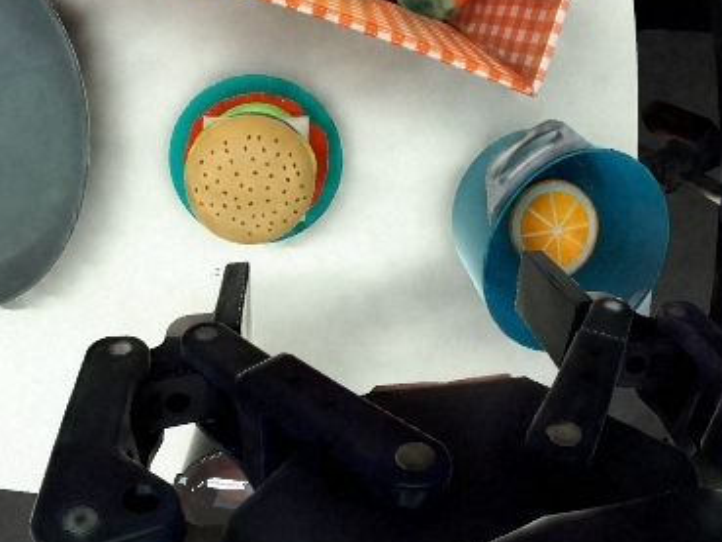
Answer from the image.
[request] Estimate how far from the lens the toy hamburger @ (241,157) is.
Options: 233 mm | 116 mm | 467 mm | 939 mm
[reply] 233 mm
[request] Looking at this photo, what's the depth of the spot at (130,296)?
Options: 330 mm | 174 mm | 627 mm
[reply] 330 mm
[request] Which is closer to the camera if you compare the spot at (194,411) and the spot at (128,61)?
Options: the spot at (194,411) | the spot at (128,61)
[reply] the spot at (194,411)
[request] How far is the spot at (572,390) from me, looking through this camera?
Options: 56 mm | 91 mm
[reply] 91 mm
